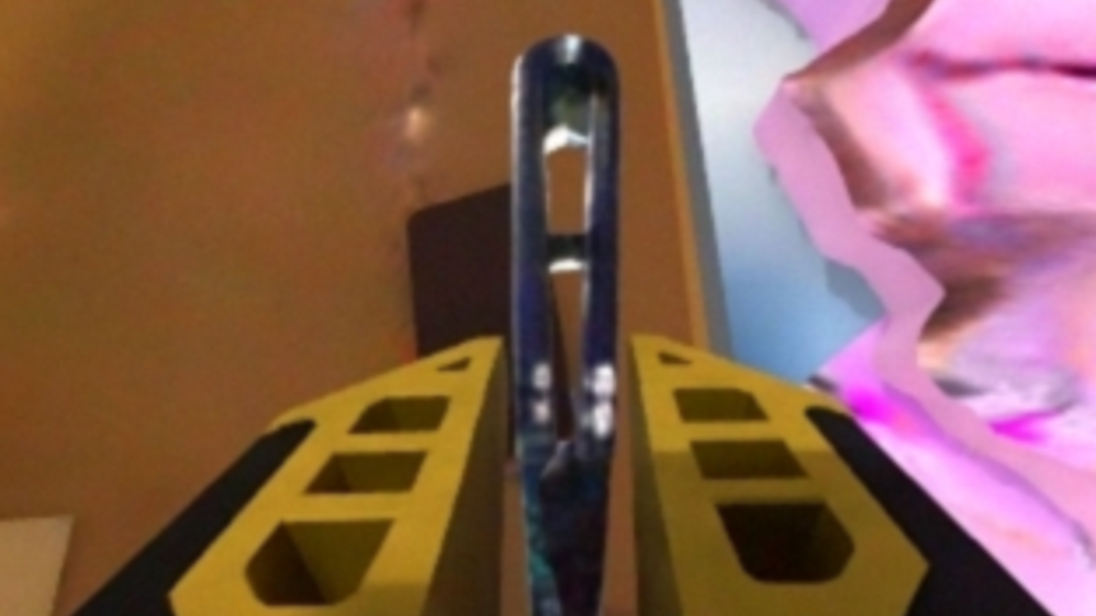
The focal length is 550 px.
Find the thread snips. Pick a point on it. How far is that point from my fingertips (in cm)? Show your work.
Where the fingertips would meet: pixel (566, 358), depth ~ 9.8 cm
Thread snips: pixel (569, 530), depth ~ 8.0 cm
Ahead = object depth - fingertip depth = 8.0 - 9.8 = -1.8 cm
Right of the fingertips ~ 0.1 cm
Down from the fingertips ~ 2.2 cm
Distance = sqrt(ahead**2 + right**2 + down**2) = sqrt((-1.8)**2 + 0.1**2 + 2.2**2) = 2.8 cm
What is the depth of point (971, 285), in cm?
15.8
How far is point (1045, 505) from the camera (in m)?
0.180
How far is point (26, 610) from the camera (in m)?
0.256
